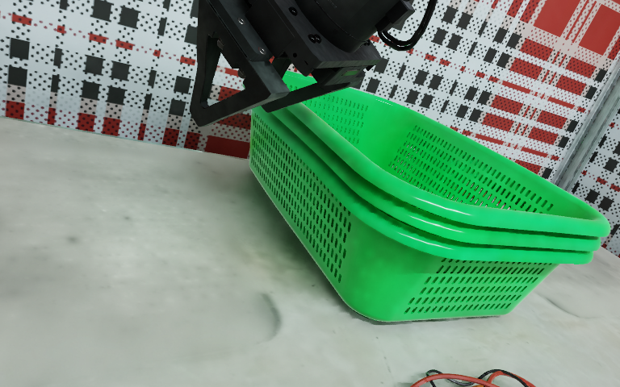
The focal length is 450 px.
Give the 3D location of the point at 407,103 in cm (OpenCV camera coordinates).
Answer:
(16.4, -15.2, 76.5)

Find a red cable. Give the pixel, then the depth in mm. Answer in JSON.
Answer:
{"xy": [421, 381], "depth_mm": 293}

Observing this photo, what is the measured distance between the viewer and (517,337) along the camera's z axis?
16.56 inches

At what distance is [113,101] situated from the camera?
600 millimetres

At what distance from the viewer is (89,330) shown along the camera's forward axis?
269 mm

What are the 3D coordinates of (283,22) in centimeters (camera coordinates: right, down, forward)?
(-1.4, -9.2, 24.4)

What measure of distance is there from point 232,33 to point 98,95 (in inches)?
16.37

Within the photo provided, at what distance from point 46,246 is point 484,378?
1.117ft

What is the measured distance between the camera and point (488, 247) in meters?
0.317

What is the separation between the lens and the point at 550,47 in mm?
793

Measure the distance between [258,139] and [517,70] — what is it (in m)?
0.530

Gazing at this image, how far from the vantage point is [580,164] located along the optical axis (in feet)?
2.977

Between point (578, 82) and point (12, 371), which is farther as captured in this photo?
point (578, 82)

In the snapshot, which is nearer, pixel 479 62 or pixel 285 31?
pixel 285 31

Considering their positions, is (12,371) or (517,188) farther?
(517,188)

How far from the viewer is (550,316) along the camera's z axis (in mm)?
482

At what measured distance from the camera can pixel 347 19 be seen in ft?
0.844
